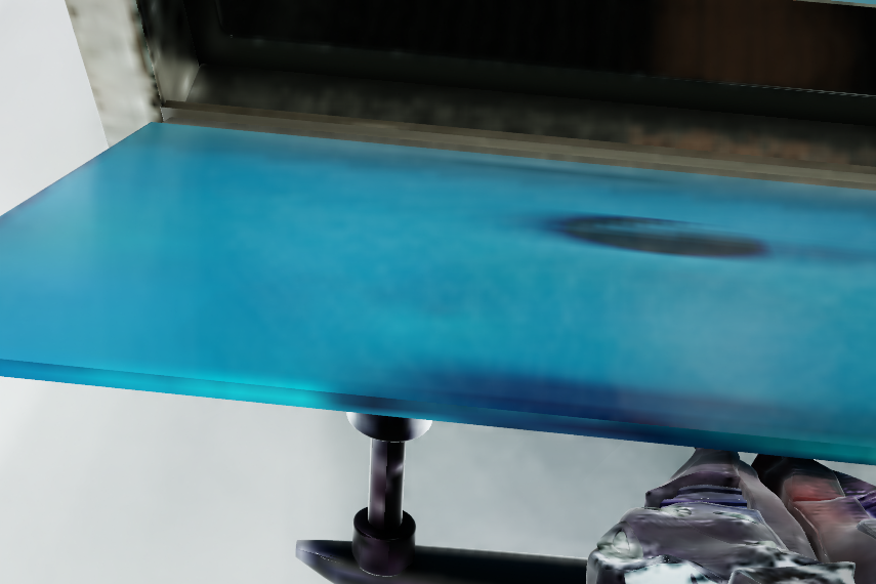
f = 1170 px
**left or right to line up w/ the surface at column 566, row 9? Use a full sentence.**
To center on the surface at column 566, row 9, the arm must translate left.

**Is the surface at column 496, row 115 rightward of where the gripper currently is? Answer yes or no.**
No

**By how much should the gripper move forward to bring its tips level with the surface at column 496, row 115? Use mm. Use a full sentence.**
Projected onto the approach axis, the distance from the fingertips to the surface at column 496, row 115 comes to 146 mm.

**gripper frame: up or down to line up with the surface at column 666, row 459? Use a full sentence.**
To aim directly at the surface at column 666, row 459, the end effector must shift, in its own frame, down.

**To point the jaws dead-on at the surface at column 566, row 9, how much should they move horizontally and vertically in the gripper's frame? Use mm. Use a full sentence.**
In the end effector's frame, pointing the fingers straight at the surface at column 566, row 9 calls for a shift of 31 mm left and 89 mm up.

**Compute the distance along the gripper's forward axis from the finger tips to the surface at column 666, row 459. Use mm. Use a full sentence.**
The forward offset of the surface at column 666, row 459 from the gripper's fingertips along the gripper's pointing direction is 107 mm.

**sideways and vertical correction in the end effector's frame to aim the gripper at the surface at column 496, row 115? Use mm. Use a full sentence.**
The sideways and vertical offset from the gripper's axis to the surface at column 496, row 115 is 50 mm left and 58 mm up.

